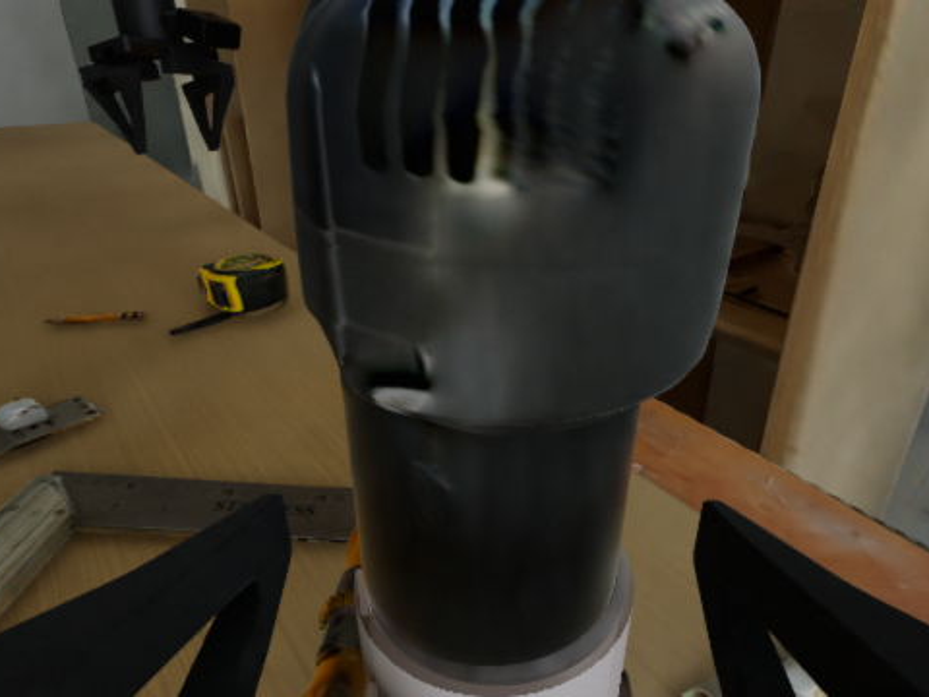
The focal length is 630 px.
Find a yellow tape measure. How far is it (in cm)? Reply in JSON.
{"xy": [240, 275], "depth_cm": 53.2}
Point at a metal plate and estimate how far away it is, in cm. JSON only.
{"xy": [12, 434], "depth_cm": 38.1}
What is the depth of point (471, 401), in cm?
9.3
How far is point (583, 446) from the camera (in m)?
0.109
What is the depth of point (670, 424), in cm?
44.5
